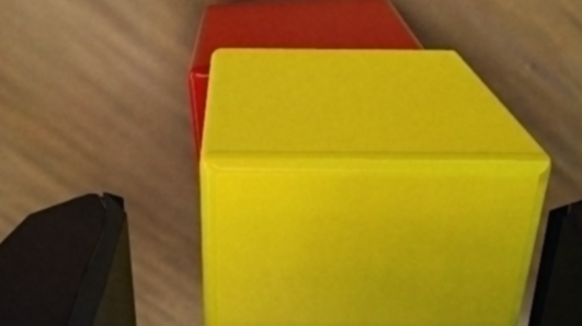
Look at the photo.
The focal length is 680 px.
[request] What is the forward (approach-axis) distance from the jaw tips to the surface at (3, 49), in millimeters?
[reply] In the gripper's forward direction, the gap from the tips to the surface at (3, 49) measures 39 millimeters.
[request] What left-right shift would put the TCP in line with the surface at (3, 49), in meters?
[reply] With respect to the gripper tips, the lateral displacement of the surface at (3, 49) is 0.053 meters to the left.
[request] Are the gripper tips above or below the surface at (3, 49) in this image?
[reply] In the image, the gripper tips are below the surface at (3, 49).
